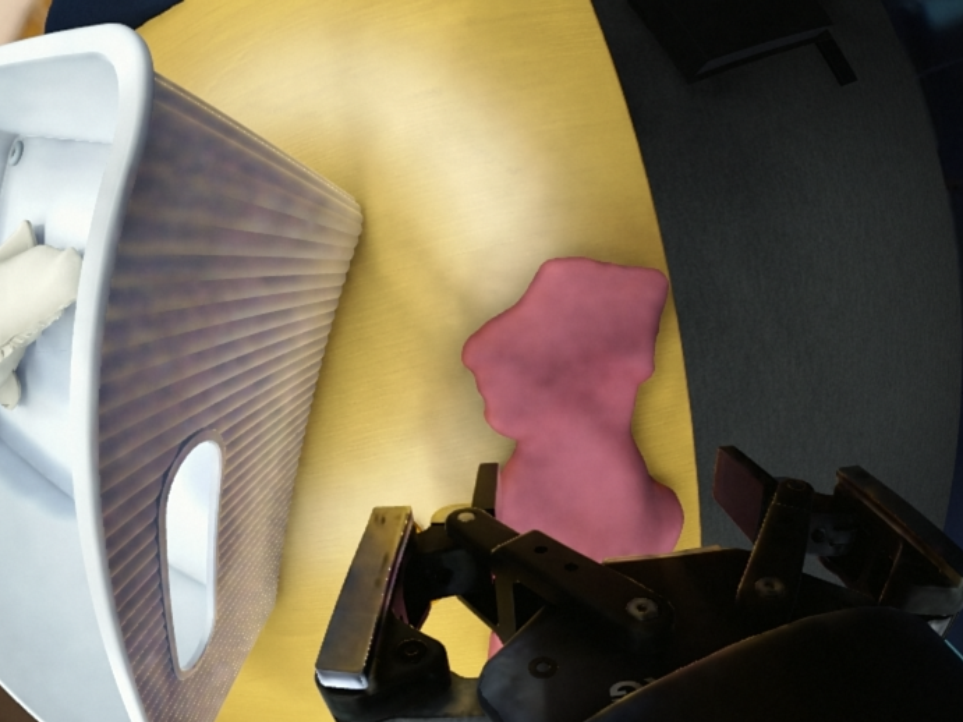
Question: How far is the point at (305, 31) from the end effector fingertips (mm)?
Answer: 268 millimeters

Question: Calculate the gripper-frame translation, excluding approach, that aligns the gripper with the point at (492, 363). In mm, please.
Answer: 45 millimeters to the left, 35 millimeters up

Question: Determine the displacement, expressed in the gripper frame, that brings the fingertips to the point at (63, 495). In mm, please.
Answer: 394 millimeters to the left, 62 millimeters down, 39 millimeters forward

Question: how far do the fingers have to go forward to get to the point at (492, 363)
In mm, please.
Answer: 31 millimeters

